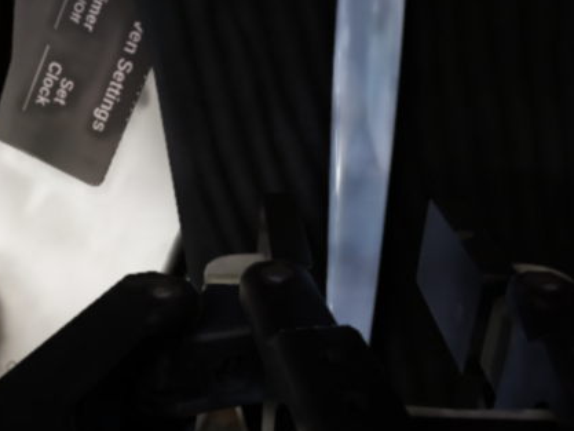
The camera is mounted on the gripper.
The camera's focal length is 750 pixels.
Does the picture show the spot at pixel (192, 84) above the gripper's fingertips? yes
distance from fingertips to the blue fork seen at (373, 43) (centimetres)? 4.5
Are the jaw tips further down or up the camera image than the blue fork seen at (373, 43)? down
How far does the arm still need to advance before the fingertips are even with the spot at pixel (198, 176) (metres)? 0.026
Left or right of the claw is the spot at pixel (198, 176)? left
